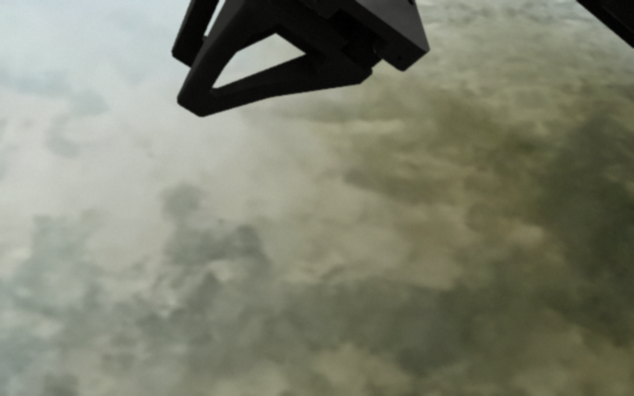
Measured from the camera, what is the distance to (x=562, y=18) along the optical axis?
2364 millimetres

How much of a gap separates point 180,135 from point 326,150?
0.741 ft

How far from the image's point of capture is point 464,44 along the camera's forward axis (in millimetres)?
2293

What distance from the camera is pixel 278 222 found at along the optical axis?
6.390 ft

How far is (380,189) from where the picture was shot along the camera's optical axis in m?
2.010

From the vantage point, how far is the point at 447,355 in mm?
1776

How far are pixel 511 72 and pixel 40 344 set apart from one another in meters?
0.927

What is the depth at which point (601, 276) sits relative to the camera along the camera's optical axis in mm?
1899

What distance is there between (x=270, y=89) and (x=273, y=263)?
1.334 m

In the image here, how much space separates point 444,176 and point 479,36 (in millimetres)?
377

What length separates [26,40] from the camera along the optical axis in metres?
2.240

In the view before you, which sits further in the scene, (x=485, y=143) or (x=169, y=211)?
(x=485, y=143)

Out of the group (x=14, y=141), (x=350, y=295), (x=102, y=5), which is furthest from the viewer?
(x=102, y=5)

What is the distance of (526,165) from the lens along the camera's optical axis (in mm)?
2067

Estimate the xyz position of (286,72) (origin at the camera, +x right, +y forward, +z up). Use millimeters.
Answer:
(-12, 556, 52)

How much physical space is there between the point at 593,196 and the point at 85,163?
2.501ft

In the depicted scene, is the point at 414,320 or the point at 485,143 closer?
the point at 414,320

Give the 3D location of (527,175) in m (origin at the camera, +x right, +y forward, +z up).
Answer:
(0.320, 2.050, 0.034)

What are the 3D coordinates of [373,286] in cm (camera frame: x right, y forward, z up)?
(7.9, 186.2, -12.2)

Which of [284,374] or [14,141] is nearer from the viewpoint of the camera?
[284,374]

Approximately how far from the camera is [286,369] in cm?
174.5

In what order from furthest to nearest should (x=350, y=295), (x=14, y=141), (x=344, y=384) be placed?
(x=14, y=141) > (x=350, y=295) > (x=344, y=384)

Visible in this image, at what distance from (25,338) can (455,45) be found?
3.029 feet
